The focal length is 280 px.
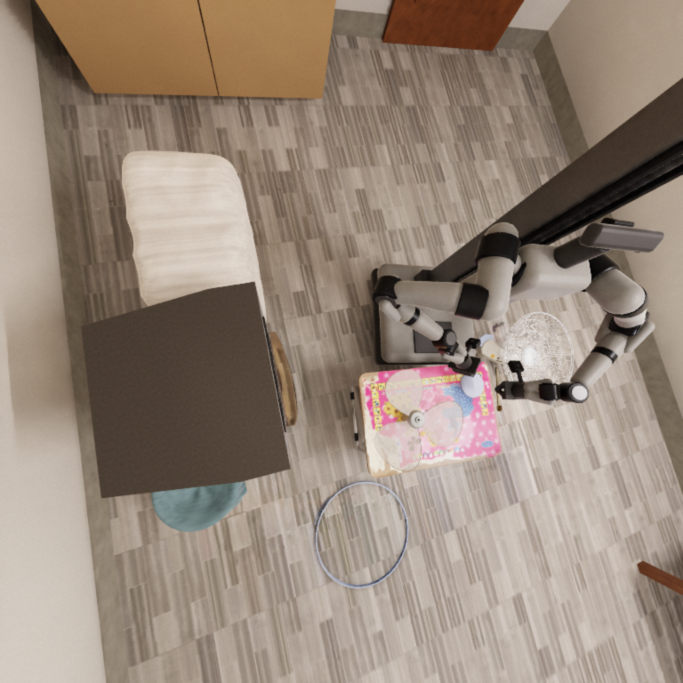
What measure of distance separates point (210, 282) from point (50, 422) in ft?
2.461

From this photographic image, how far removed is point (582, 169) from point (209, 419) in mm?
957

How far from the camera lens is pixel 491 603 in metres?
1.356

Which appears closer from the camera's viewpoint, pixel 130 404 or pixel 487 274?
pixel 130 404

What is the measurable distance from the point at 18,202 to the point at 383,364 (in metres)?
1.490

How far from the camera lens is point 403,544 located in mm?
1311

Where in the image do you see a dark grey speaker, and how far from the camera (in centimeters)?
(188, 397), 56.3 centimeters

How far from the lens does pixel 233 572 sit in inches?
45.28

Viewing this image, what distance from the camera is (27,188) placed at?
3.304 feet

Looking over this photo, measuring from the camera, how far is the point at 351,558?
1.254m

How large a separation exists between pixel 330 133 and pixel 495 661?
9.307 ft

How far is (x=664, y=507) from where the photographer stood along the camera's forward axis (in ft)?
5.459

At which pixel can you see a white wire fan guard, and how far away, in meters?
[525,361], 1.401 meters

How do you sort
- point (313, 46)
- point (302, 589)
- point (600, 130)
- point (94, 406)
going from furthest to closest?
1. point (600, 130)
2. point (313, 46)
3. point (302, 589)
4. point (94, 406)

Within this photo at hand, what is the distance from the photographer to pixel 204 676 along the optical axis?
1077 mm

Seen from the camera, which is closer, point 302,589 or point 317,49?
point 302,589

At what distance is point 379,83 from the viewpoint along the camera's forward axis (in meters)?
1.705

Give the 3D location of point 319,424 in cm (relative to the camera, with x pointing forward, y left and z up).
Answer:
(131.5, 10.4, -39.6)

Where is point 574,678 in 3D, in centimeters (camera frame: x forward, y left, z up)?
(138.5, -116.6, -168.8)
